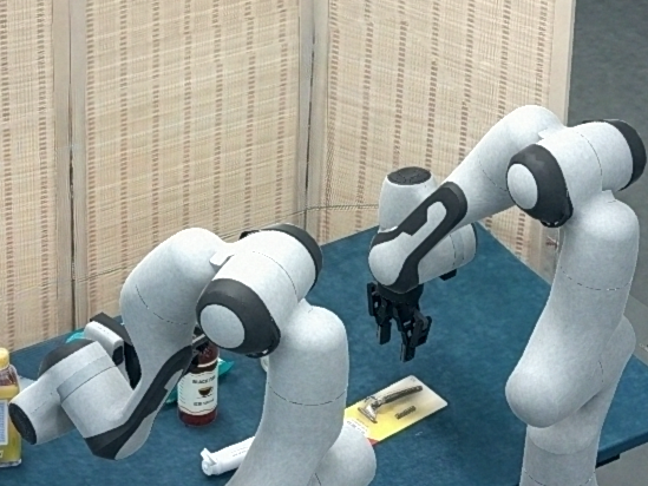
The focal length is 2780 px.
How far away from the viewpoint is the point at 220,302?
11.882ft

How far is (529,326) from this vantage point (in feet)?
15.718

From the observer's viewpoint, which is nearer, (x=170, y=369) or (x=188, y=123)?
(x=170, y=369)

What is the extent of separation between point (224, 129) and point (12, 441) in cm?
88.6

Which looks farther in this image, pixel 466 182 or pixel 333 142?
pixel 333 142

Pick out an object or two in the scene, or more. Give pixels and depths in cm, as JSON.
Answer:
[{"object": "yellow razor card pack", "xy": [367, 416], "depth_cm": 455.3}]

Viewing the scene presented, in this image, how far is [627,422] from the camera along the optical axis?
15.040 ft

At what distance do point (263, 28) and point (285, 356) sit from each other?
1.381 metres

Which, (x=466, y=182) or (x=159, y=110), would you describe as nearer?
(x=466, y=182)

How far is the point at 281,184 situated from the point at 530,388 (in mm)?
1252

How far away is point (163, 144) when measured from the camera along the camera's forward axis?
4982mm

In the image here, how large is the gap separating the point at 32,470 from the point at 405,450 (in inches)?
23.65

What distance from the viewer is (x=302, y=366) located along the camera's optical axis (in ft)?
12.086

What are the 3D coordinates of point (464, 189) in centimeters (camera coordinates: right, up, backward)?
(20.7, 7.9, -410.6)

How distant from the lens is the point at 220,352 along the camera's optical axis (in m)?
4.689

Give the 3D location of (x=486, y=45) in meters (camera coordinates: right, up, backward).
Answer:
(0.283, 0.344, -4.829)

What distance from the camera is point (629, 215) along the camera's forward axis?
12.940ft

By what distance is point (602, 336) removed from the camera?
402.5cm
